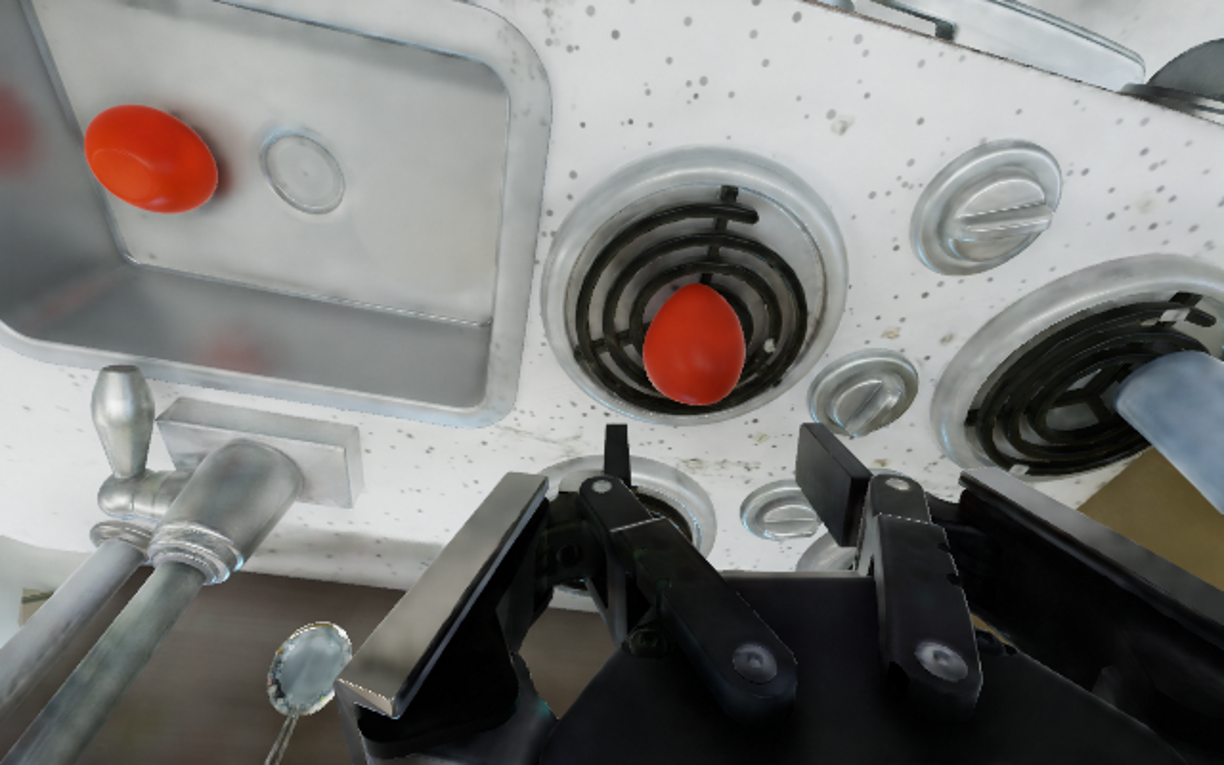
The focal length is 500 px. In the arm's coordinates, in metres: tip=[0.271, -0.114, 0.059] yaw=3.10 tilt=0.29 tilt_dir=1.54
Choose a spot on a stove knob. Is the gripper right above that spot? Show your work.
Stove knob: at (1006, 199)
Going straight down, the gripper lands at: (698, 388)
Gap right in the image ≈ 0.116 m
Gap up in the image ≈ 0.057 m
Image right, in the arm's axes = (cos(yaw), sin(yaw)) = (cos(3.10), sin(3.10)) = (-0.999, 0.042)
Image up, in the arm's axes = (-sin(yaw), cos(yaw)) = (-0.042, -0.999)
Move = gap right · image right + gap up · image up = 0.116 · (-0.999, 0.042) + 0.057 · (-0.042, -0.999) = (-0.118, -0.052) m
Target = tip + move = (0.271, -0.114) + (-0.118, -0.052) = (0.153, -0.166) m
Distance to move = √((-0.118)² + (-0.052)²) = 0.129 m
Lined up (within 0.02 m)? 0.129 ≥ 0.02, so no
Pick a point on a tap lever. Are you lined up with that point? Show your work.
Tap lever: at (113, 400)
Going straight down, the gripper lands at: (698, 388)
Gap right in the image ≈ -0.253 m
Gap up in the image ≈ -0.022 m
Image right, in the arm's axes = (cos(yaw), sin(yaw)) = (cos(3.10), sin(3.10)) = (-0.999, 0.042)
Image up, in the arm's axes = (-sin(yaw), cos(yaw)) = (-0.042, -0.999)
Move = gap right · image right + gap up · image up = -0.253 · (-0.999, 0.042) + (-0.022) · (-0.042, -0.999) = (0.254, 0.011) m
Target = tip + move = (0.271, -0.114) + (0.254, 0.011) = (0.525, -0.103) m
Distance to move = √(0.254² + 0.011²) = 0.254 m
Lined up (within 0.02 m)? 0.254 ≥ 0.02, so no
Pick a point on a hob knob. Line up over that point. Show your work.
Hob knob: at (873, 406)
Going straight down, the gripper lands at: (698, 388)
Gap right in the image ≈ 0.093 m
Gap up in the image ≈ -0.039 m
Image right, in the arm's axes = (cos(yaw), sin(yaw)) = (cos(3.10), sin(3.10)) = (-0.999, 0.042)
Image up, in the arm's axes = (-sin(yaw), cos(yaw)) = (-0.042, -0.999)
Move = gap right · image right + gap up · image up = 0.093 · (-0.999, 0.042) + (-0.039) · (-0.042, -0.999) = (-0.091, 0.043) m
Target = tip + move = (0.271, -0.114) + (-0.091, 0.043) = (0.180, -0.071) m
Distance to move = √((-0.091)² + 0.043²) = 0.101 m
Lined up before moving (within 0.02 m)? 0.101 ≥ 0.02, so no
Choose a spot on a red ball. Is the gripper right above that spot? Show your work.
Red ball: at (157, 178)
Going straight down, the gripper lands at: (698, 388)
Gap right in the image ≈ -0.236 m
Gap up in the image ≈ 0.056 m
Image right, in the arm's axes = (cos(yaw), sin(yaw)) = (cos(3.10), sin(3.10)) = (-0.999, 0.042)
Image up, in the arm's axes = (-sin(yaw), cos(yaw)) = (-0.042, -0.999)
Move = gap right · image right + gap up · image up = -0.236 · (-0.999, 0.042) + 0.056 · (-0.042, -0.999) = (0.233, -0.066) m
Target = tip + move = (0.271, -0.114) + (0.233, -0.066) = (0.504, -0.180) m
Distance to move = √(0.233² + (-0.066)²) = 0.242 m
Lined up (within 0.02 m)? 0.242 ≥ 0.02, so no
